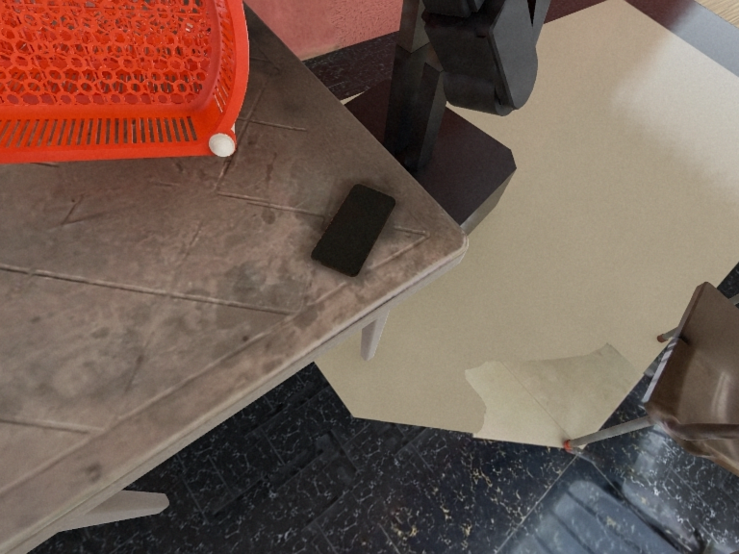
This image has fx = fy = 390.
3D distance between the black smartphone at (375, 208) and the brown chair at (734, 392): 87.8 cm
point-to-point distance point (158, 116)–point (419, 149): 88.4 cm
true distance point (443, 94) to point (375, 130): 34.2 cm
